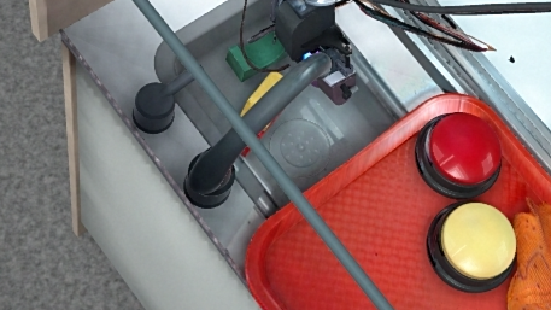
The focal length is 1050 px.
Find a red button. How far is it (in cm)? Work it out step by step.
Pixel: (459, 161)
Edges: (457, 112), (457, 200)
Span in pixels = 200 − 112 = 88 px
Physical span ≈ 8.4 cm
Depth = focal length × physical span ÷ span in pixels = 1050 × 8.4 ÷ 88 = 100.2 cm
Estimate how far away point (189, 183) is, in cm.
90.5
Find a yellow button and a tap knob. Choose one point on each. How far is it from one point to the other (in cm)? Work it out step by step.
Yellow button: pixel (462, 249), depth ≈ 95.8 cm
Tap knob: pixel (158, 120), depth ≈ 94.8 cm
Difference in the image plane ≈ 29.9 cm
Depth difference = 95.8 − 94.8 = 1.0 cm
Straight-line distance = √(difference in the image plane² + depth difference²) = √(29.9² + 1.0²) = 29.9 cm
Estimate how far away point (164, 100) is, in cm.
94.8
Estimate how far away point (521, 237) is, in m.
0.99
